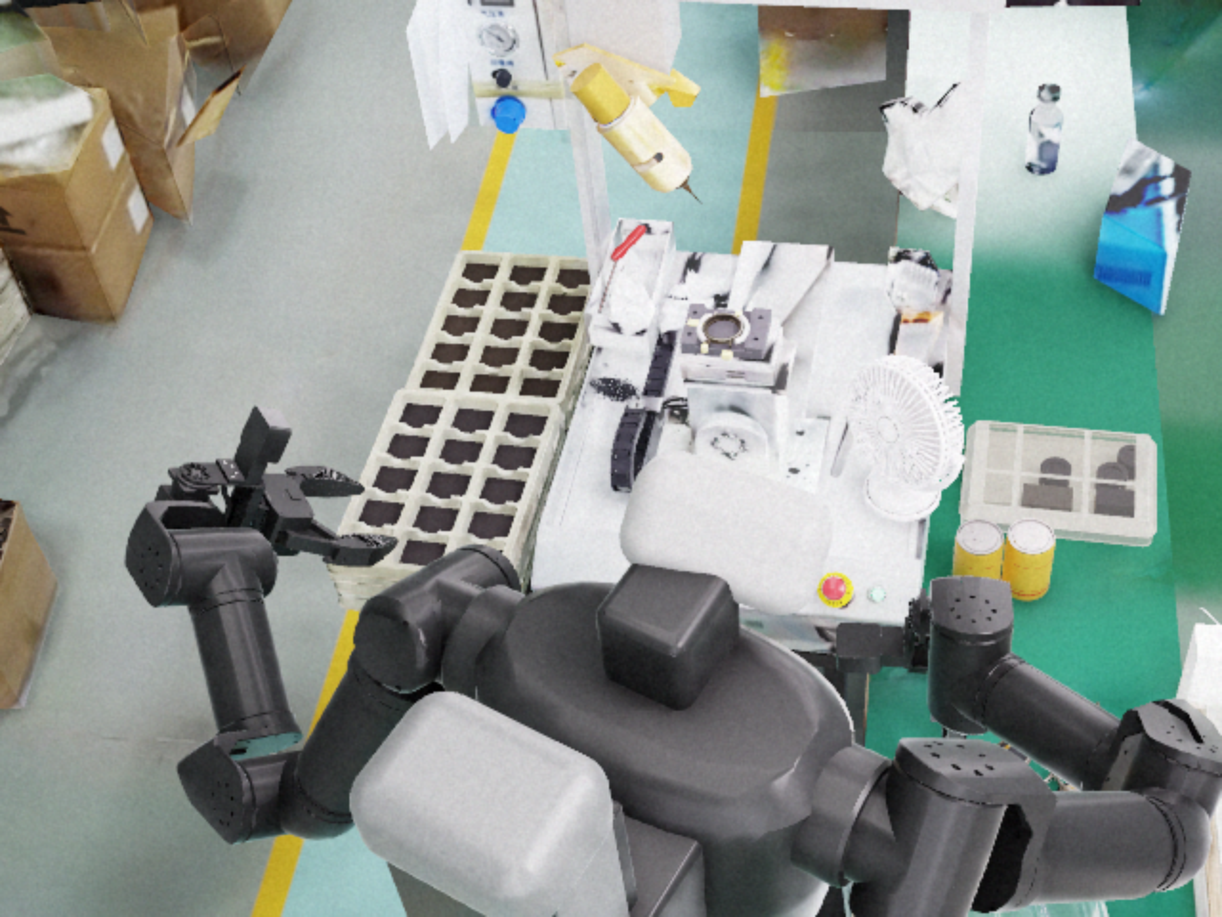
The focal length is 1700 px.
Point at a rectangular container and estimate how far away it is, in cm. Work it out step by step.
Pixel: (1032, 463)
Opposite edges: (962, 474), (1156, 491)
Size in pixels = √((1156 - 962)² + (491 - 474)²) = 195 px
Real size ≈ 23.3 cm
Distance from the camera = focal length × real size / size in pixels = 1700 × 23.3 / 195 = 203.1 cm
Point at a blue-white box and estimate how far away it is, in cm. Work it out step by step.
Pixel: (1142, 230)
Opposite edges: (1127, 296), (1156, 151)
Size in pixels = √((1156 - 1127)² + (296 - 151)²) = 148 px
Real size ≈ 21.7 cm
Distance from the camera = focal length × real size / size in pixels = 1700 × 21.7 / 148 = 249.3 cm
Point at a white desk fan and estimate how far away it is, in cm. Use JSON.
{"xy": [898, 425], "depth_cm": 189.1}
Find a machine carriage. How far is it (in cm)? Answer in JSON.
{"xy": [751, 383], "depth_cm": 187.1}
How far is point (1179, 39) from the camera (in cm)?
280.7
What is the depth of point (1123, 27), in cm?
284.1
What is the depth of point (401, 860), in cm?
109.1
